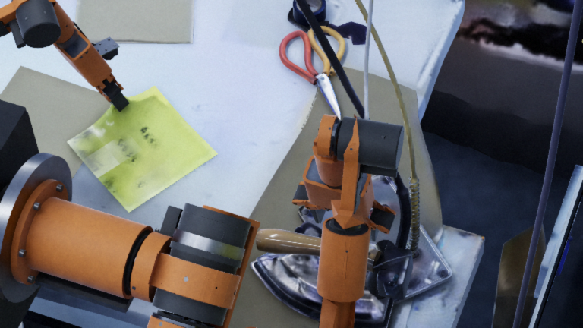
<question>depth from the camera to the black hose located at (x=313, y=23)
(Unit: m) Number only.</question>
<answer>1.89</answer>
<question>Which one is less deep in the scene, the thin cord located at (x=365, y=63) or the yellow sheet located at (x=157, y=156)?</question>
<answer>thin cord</answer>
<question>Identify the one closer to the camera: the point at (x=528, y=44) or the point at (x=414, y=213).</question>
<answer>point at (x=414, y=213)</answer>
